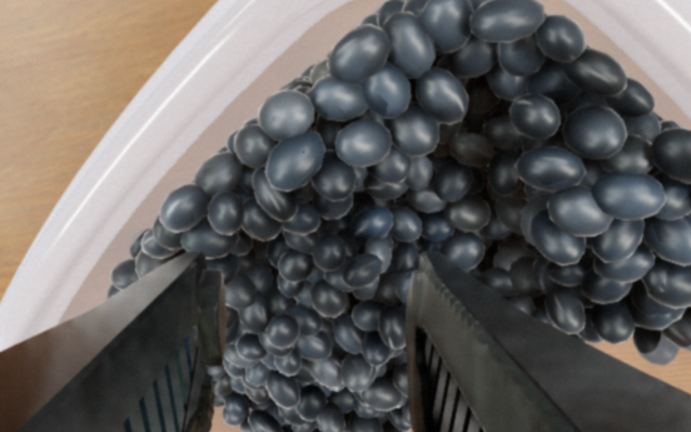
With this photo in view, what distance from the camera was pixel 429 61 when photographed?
10.6 cm

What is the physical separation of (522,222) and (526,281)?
0.93 inches

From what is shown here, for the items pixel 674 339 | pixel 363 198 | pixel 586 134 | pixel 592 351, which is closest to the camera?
pixel 592 351

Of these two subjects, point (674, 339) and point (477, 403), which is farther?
point (674, 339)

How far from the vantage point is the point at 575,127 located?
103 millimetres

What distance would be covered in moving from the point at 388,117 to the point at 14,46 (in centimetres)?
12.0

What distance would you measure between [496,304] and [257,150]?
50 mm

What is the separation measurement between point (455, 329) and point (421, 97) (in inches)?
1.82

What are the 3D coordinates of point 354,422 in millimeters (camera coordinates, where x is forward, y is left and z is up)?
(165, -2, -55)

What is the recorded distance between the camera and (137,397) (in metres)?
0.07

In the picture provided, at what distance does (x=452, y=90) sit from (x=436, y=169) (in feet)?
0.12

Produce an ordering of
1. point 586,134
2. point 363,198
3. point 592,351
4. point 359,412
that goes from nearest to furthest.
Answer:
point 592,351 < point 586,134 < point 363,198 < point 359,412

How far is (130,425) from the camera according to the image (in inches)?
2.76

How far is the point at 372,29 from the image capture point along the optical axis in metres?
0.10

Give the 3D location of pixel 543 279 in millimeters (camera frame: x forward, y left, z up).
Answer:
(132, -42, -14)

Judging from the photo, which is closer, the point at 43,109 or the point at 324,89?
the point at 324,89

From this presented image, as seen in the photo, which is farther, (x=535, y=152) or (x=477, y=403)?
(x=535, y=152)

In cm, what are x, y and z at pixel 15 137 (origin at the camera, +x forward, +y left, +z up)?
(18.3, 9.9, 2.4)

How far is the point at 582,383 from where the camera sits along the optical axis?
56 millimetres

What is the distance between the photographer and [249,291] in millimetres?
139

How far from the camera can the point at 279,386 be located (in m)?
0.15

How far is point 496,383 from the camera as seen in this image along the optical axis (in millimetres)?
63

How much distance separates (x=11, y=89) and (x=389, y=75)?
0.13m
